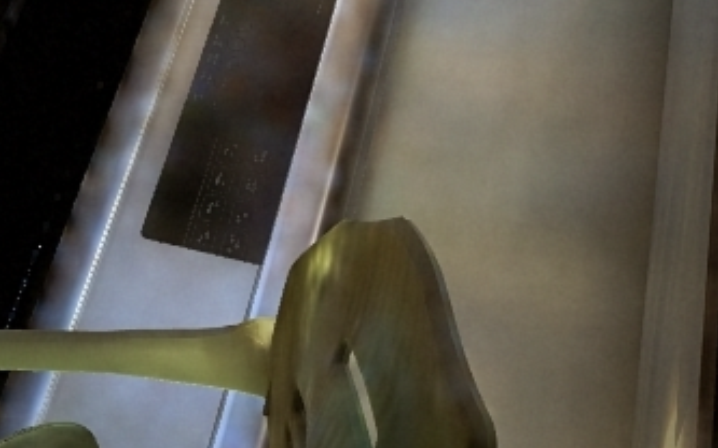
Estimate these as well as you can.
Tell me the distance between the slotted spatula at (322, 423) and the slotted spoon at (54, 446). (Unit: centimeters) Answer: 30.5 cm.
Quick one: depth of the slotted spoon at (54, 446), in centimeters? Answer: 47.4 cm.
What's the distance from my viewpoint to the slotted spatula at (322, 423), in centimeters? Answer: 19.7 cm.
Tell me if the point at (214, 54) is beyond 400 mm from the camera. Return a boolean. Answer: True
